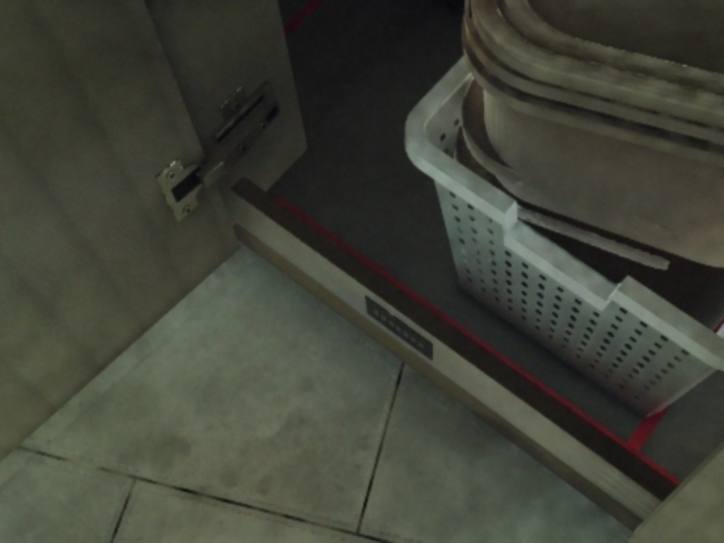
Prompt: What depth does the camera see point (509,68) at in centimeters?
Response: It's about 47.5 cm away.

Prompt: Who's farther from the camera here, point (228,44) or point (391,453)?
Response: Point (391,453) is the more distant one.

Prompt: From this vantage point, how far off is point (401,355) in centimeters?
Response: It's about 79.8 cm away.

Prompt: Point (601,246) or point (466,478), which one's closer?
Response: Point (601,246) sits closer.

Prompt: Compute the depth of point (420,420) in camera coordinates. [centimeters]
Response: Estimated at 79.0 cm.

